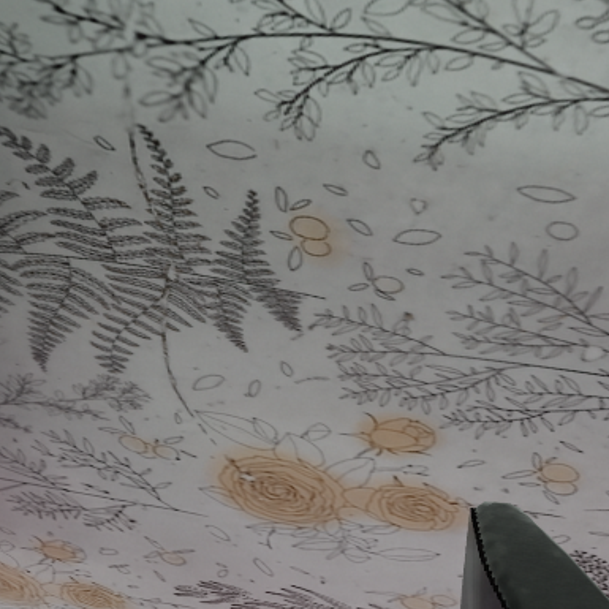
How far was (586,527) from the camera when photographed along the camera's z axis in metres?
0.337

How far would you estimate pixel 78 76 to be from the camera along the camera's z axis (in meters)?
0.241

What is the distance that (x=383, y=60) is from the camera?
0.220m

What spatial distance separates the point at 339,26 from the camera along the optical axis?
0.216 metres

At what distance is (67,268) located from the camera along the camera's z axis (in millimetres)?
294

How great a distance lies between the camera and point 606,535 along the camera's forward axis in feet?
1.109

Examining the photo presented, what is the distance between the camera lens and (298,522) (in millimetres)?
374

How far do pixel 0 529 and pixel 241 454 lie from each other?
0.427ft

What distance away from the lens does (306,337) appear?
0.966 feet

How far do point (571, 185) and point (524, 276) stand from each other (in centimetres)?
3.0

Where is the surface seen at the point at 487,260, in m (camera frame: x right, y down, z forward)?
(0.041, -0.010, 0.257)

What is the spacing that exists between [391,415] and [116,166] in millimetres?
105

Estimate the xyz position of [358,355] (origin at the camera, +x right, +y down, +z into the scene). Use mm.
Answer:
(14, 13, 295)

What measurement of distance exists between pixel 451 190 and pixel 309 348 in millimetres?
72

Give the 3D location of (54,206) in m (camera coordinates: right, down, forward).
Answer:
(-0.060, -0.023, 0.276)

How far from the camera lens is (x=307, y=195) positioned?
254mm
